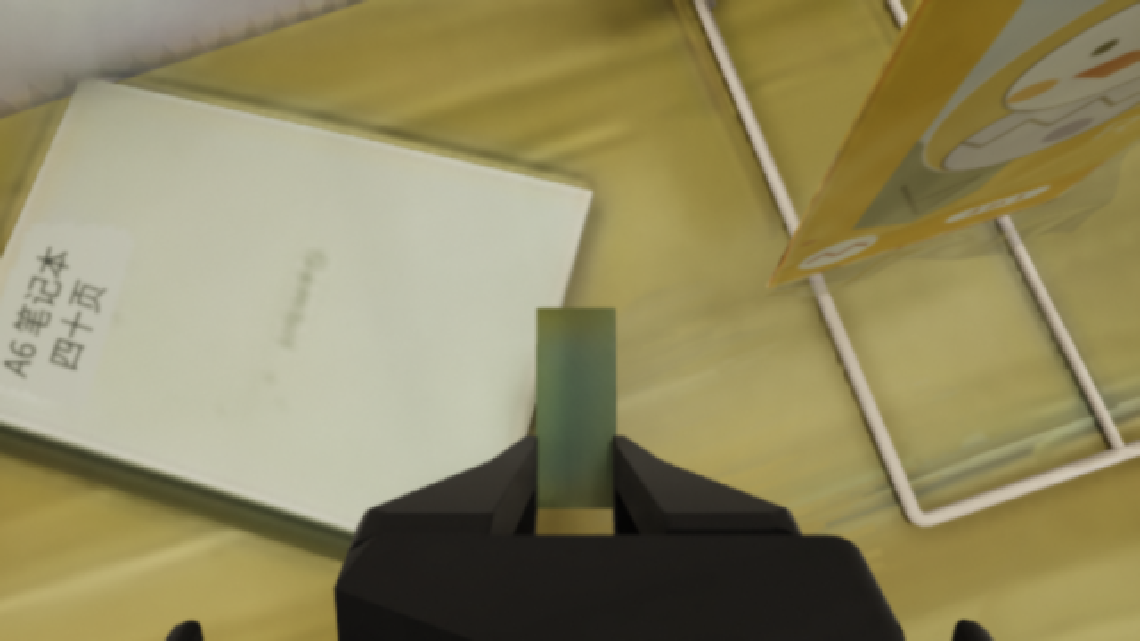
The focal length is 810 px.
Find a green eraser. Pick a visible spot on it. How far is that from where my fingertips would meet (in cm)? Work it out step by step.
Where the fingertips would meet: at (574, 459), depth ≈ 19.1 cm
Green eraser: at (583, 413), depth ≈ 18.9 cm
Forward = object depth - fingertip depth = 18.9 - 19.1 = -0.2 cm
Right of the fingertips ≈ 0.2 cm
Down from the fingertips ≈ -1.1 cm
Straight-line distance = sqrt(forward^2 + right^2 + down^2) = sqrt((-0.2)^2 + 0.2^2 + (-1.1)^2) = 1.1 cm
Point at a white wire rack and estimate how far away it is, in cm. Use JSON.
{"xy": [1101, 462], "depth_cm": 25.1}
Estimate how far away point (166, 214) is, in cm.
29.6
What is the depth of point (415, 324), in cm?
27.9
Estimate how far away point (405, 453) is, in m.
0.27
